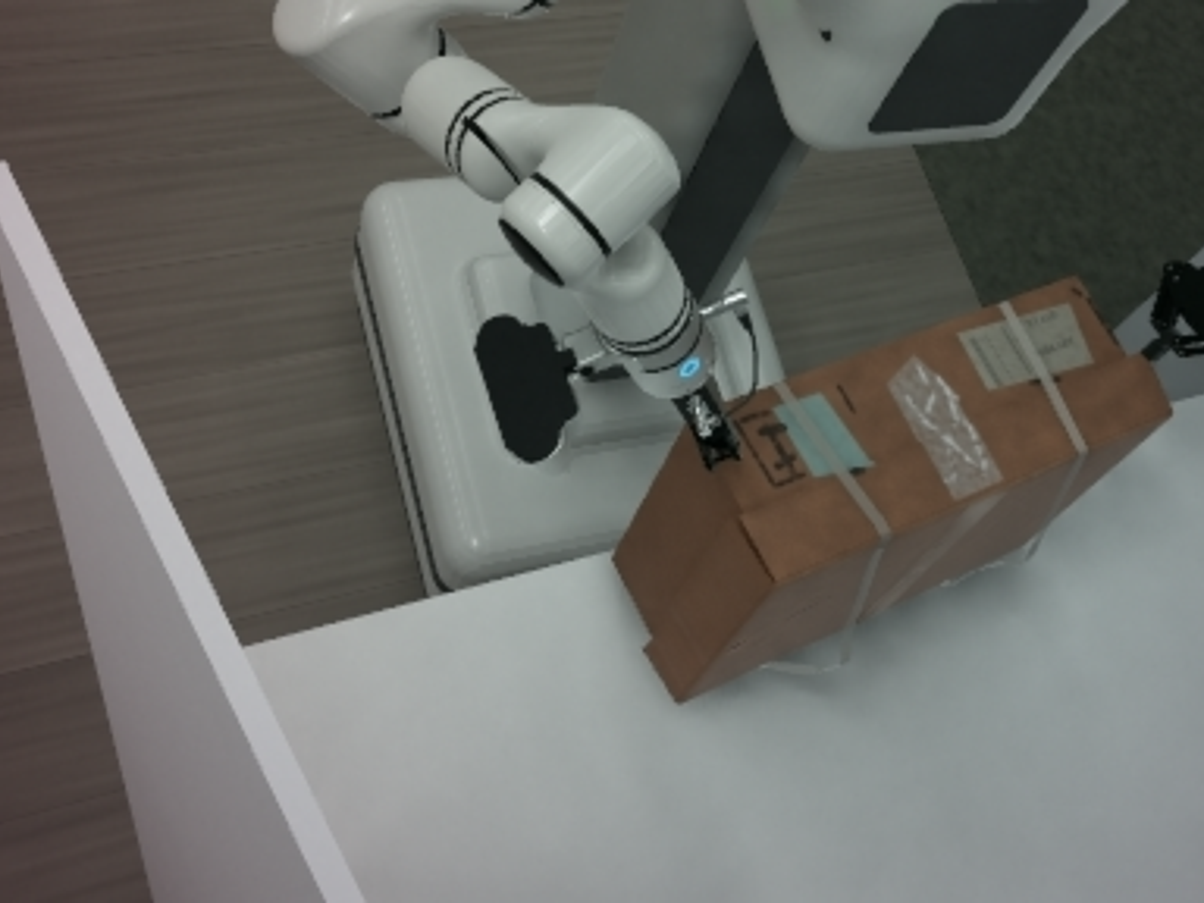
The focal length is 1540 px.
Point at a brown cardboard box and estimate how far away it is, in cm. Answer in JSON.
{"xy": [948, 434], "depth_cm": 117.9}
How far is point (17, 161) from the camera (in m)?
2.132
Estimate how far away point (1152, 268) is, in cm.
270.7
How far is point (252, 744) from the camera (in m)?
0.237
